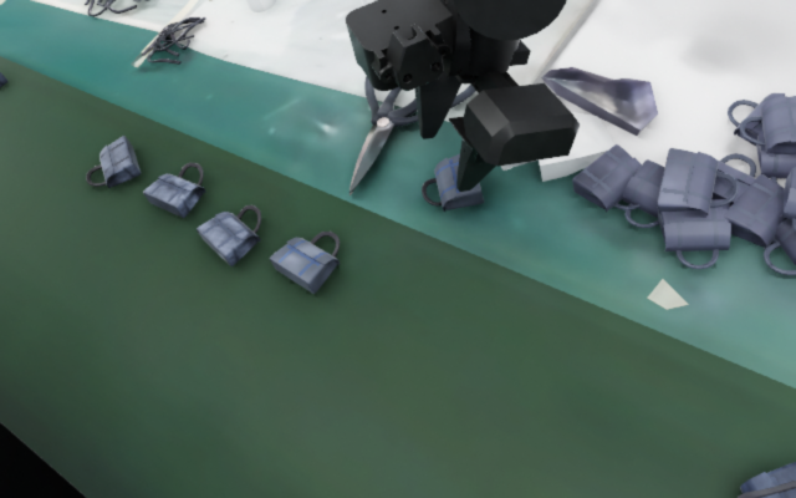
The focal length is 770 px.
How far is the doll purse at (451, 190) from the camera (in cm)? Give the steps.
Actual size ≈ 4.3 cm
Opposite edges: (443, 159), (456, 209)
Apparent size = √((456 - 443)² + (209 - 159)²) = 52 px
Depth = focal length · actual size / apparent size = 770 · 4.3 / 52 = 63.7 cm
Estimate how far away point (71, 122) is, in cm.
79.3
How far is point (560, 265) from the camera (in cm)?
54.6
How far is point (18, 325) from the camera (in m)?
0.64
